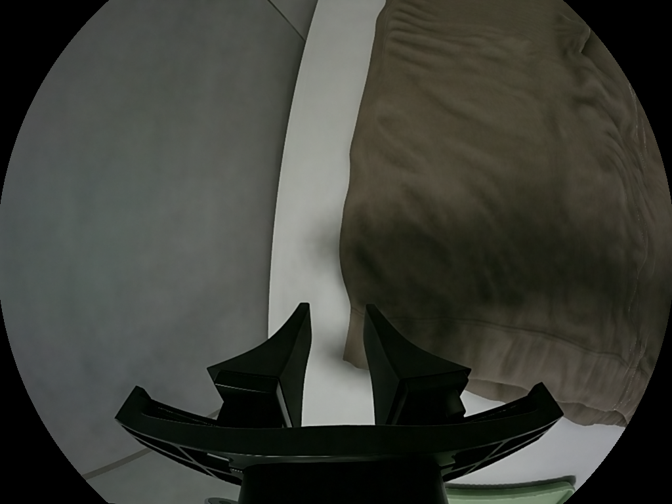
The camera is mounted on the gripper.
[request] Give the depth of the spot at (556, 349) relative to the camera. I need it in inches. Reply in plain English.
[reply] It's about 3.8 in away.
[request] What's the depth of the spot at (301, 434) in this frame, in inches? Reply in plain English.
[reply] The camera is 1.5 in from the spot at (301, 434).
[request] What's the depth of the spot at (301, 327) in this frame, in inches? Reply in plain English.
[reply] 3.9 in from the camera.
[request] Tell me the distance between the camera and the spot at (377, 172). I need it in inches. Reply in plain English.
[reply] Close to 6.2 in.
